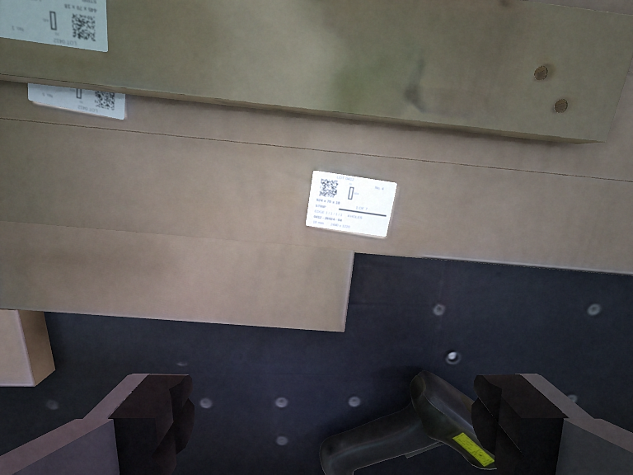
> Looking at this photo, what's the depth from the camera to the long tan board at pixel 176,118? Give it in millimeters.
200
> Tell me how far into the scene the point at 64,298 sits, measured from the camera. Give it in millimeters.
229
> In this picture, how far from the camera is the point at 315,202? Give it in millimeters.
217
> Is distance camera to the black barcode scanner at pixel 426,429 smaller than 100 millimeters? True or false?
false
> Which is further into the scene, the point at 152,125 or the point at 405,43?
point at 152,125
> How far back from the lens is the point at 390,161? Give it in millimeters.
211
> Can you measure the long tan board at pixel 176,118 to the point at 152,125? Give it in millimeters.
17
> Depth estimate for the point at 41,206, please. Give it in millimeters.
212
